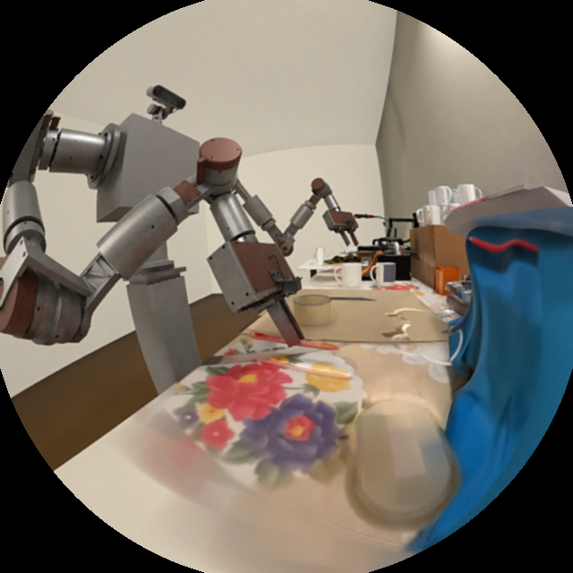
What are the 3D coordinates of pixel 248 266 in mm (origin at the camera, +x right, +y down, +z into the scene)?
(-50, -26, 263)

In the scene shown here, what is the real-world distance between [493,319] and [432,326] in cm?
21.6

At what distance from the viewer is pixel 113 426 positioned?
740 mm

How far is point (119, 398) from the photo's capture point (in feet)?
3.301

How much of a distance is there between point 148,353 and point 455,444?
0.695m

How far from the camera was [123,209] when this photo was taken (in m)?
0.342

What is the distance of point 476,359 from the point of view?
18.3 cm

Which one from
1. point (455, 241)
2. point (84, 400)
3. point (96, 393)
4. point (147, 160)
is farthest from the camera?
point (96, 393)

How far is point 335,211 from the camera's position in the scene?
843 mm

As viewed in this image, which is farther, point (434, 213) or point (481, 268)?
point (434, 213)

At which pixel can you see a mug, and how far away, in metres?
(387, 269), 0.741 metres

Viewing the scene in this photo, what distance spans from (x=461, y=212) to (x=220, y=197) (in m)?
0.424

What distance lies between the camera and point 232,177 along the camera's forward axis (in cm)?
28.9

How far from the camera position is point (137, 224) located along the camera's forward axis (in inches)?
7.98

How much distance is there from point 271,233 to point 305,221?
17.2cm

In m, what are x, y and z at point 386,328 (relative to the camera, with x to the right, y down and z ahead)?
(0.210, 0.088, 0.391)

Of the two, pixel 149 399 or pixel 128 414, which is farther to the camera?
pixel 149 399

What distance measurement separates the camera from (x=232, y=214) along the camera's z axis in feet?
0.995
